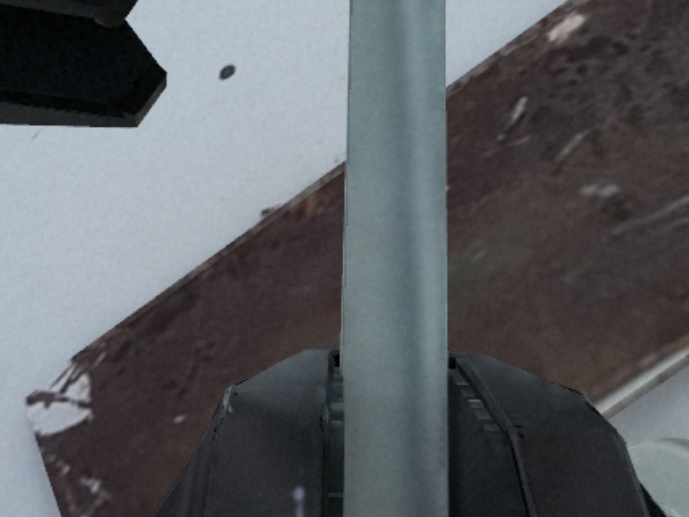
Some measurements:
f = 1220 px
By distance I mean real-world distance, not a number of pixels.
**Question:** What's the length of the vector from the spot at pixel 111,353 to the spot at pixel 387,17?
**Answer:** 204 millimetres

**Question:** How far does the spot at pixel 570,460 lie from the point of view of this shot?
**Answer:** 78 millimetres

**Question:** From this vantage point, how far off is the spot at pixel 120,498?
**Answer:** 272 millimetres

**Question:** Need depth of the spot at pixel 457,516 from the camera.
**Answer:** 98 millimetres

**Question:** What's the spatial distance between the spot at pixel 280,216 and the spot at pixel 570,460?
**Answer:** 234 millimetres

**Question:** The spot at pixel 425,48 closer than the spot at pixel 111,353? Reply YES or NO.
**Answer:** YES

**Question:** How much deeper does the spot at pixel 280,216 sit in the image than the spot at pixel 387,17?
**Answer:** 195 millimetres

